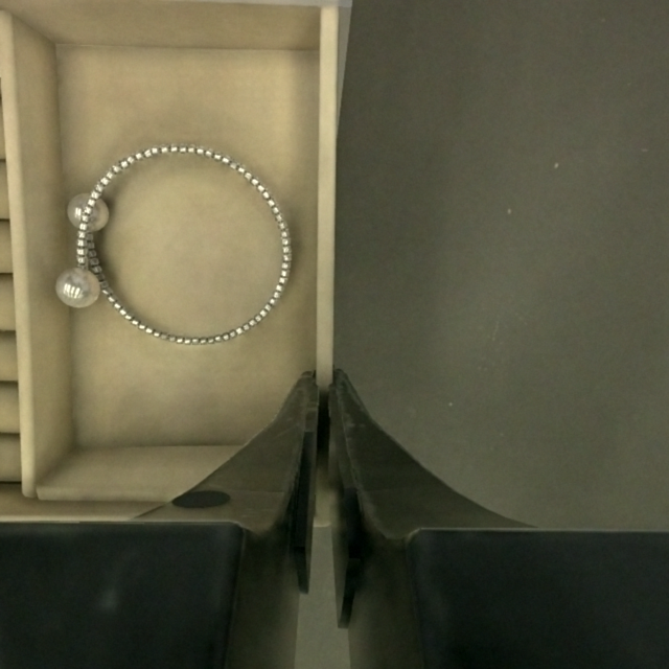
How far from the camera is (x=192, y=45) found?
137 millimetres

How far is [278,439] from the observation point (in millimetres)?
94

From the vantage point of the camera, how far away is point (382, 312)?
0.224 metres

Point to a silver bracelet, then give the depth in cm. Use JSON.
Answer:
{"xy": [83, 285], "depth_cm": 13.4}

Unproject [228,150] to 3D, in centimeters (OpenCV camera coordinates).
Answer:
(-3.0, -5.2, 14.4)

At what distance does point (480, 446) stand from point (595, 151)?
0.458ft

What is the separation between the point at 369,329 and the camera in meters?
0.225

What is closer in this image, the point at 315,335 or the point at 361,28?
the point at 315,335

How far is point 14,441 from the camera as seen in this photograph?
0.476ft

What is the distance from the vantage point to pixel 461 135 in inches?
8.58

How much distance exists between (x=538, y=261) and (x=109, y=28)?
0.596ft

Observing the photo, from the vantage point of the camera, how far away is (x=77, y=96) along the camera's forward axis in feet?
0.463

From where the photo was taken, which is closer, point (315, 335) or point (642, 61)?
point (315, 335)

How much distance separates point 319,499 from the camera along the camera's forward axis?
13.4 cm

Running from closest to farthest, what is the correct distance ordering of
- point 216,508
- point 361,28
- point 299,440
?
point 216,508 → point 299,440 → point 361,28

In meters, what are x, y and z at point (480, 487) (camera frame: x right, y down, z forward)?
(0.067, 0.070, 0.233)

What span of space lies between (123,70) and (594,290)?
20.1 centimetres

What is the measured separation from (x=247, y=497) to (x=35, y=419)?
0.324 ft
